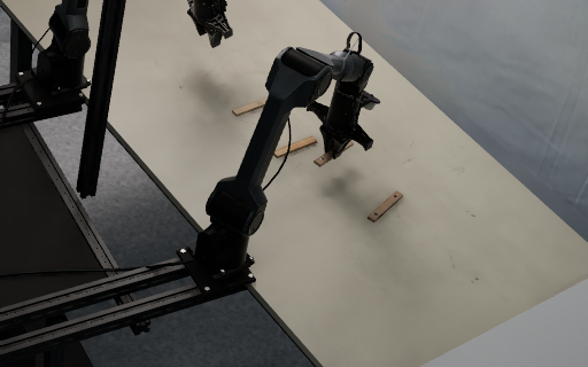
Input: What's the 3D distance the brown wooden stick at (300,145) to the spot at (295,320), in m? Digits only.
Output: 0.49
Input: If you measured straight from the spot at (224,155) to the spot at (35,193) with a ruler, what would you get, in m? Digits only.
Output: 0.40
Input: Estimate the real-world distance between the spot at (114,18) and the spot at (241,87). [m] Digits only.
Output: 0.63
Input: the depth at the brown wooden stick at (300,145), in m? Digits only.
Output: 2.84
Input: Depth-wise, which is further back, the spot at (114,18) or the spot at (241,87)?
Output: spot at (241,87)
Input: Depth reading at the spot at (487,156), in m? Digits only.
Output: 2.93
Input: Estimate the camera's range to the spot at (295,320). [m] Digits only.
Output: 2.49
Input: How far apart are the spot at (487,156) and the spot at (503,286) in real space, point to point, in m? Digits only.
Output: 0.39
